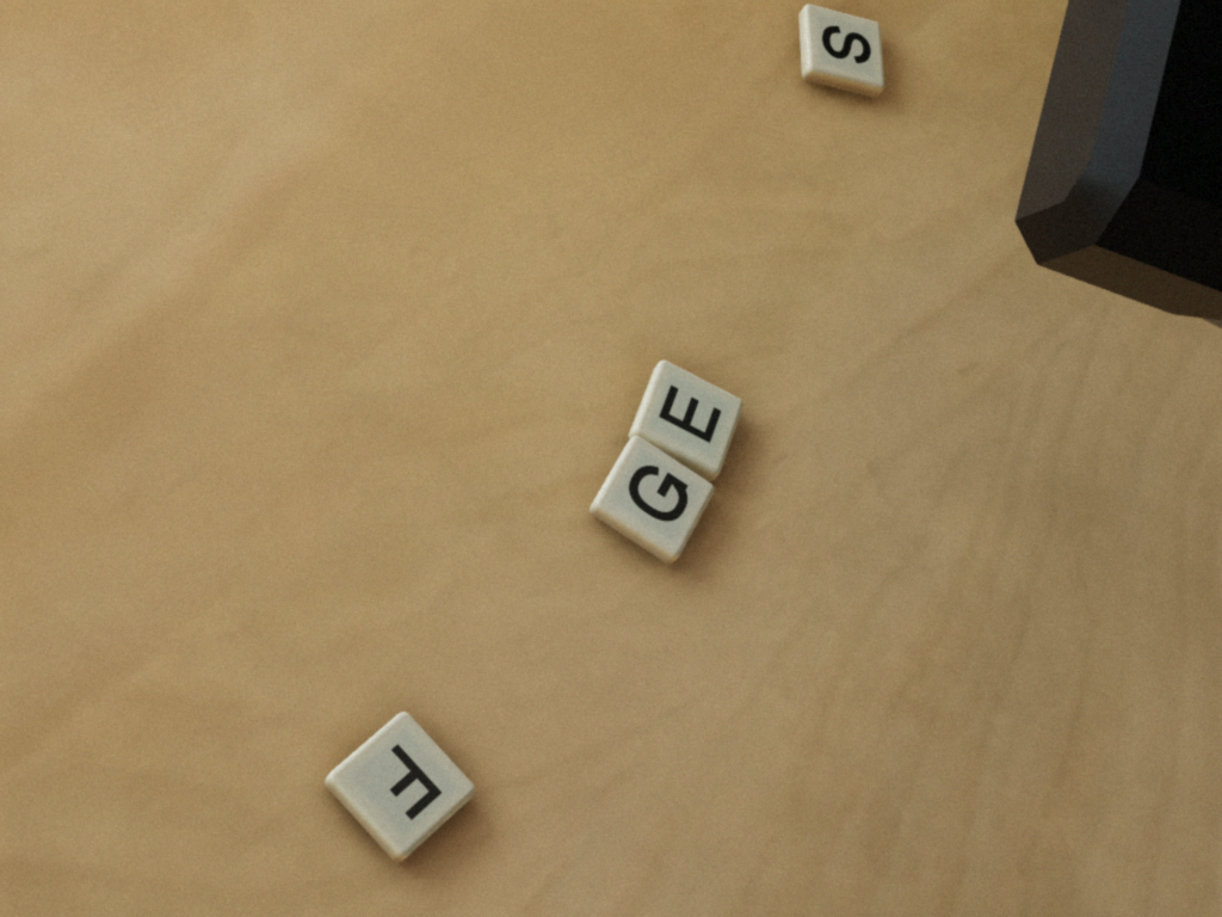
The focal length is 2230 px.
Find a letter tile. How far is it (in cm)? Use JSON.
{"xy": [401, 785], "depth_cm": 36.9}
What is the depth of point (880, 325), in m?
0.458
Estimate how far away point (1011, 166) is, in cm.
49.2
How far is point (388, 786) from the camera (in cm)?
36.8
